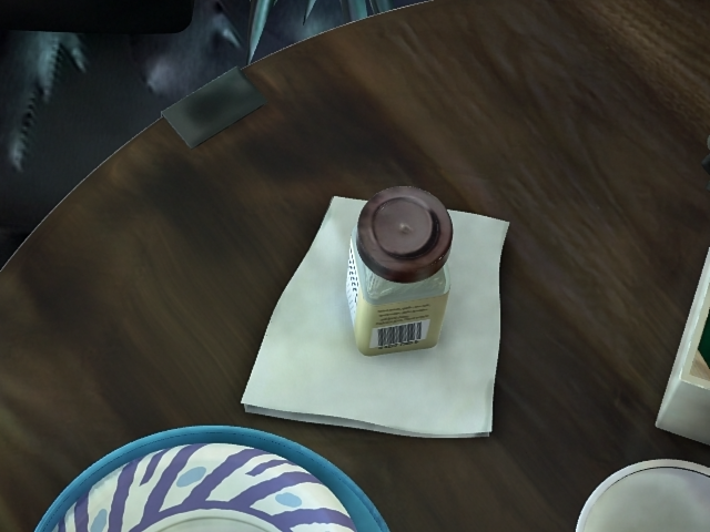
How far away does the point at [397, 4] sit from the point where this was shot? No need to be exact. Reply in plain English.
In camera coordinates, the point at [397, 4] has a depth of 1.88 m.
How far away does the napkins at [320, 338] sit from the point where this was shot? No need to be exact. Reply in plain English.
In camera coordinates, the napkins at [320, 338] has a depth of 0.98 m.
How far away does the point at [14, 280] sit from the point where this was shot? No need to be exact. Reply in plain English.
In camera coordinates, the point at [14, 280] has a depth of 1.01 m.
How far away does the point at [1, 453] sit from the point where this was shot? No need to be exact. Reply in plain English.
In camera coordinates, the point at [1, 453] has a depth of 0.97 m.
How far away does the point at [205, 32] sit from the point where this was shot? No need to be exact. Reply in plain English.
In camera coordinates, the point at [205, 32] has a depth of 1.86 m.
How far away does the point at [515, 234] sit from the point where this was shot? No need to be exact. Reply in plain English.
In camera coordinates, the point at [515, 234] has a depth of 1.03 m.
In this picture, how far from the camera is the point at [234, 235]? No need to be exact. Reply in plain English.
The depth of the point at [234, 235] is 1.03 m.
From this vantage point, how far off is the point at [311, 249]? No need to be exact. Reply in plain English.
Measured from the camera, the point at [311, 249] is 1.00 m away.
